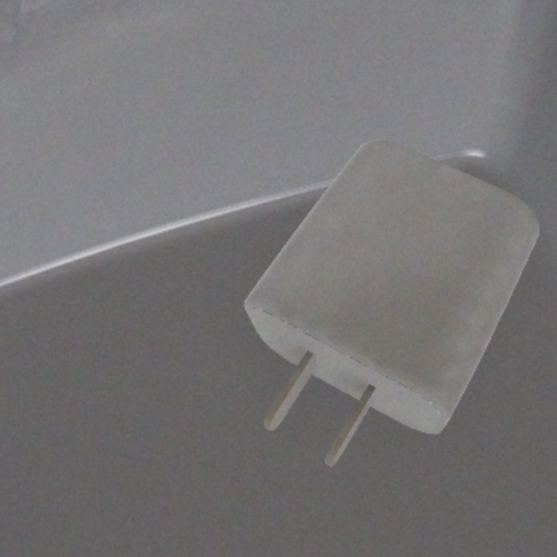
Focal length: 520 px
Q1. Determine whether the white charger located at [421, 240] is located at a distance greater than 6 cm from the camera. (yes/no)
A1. yes

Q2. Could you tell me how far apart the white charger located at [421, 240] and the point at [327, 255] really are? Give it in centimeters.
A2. 1.7

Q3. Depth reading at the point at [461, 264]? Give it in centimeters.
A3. 8.4

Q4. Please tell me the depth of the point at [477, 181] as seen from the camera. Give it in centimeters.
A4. 9.2

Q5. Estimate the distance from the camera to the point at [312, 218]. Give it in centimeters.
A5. 9.5

